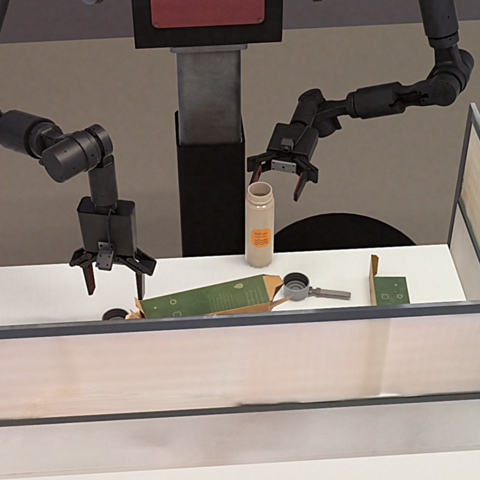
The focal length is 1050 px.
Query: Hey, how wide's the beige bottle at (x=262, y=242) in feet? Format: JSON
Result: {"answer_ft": 0.2}
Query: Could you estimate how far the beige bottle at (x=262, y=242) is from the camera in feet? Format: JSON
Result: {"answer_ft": 6.9}
